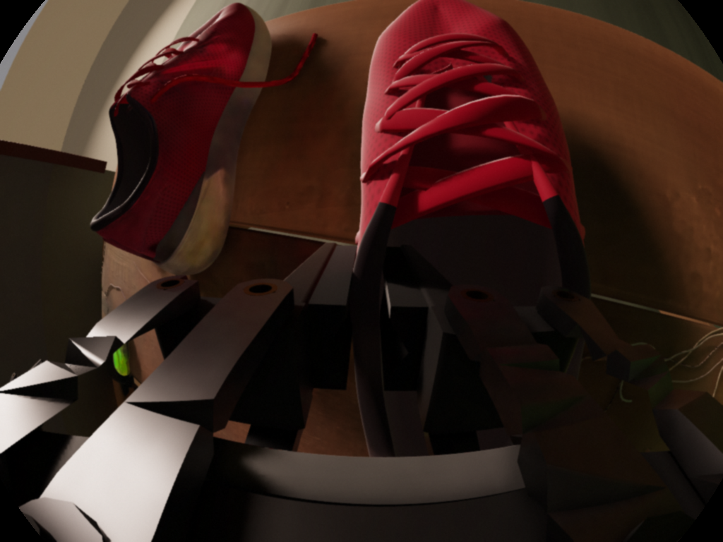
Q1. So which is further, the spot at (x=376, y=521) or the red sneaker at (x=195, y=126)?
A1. The red sneaker at (x=195, y=126) sits farther back.

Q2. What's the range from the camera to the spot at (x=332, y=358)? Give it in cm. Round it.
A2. 6 cm from the camera.

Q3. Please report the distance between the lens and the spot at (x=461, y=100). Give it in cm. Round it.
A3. I'd say 8 cm.

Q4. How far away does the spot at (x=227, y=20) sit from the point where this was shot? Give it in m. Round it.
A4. It's 0.17 m away.

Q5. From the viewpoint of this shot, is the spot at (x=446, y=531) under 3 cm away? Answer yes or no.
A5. Yes.

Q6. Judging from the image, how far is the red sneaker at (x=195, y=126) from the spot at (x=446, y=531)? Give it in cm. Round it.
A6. I'd say 25 cm.

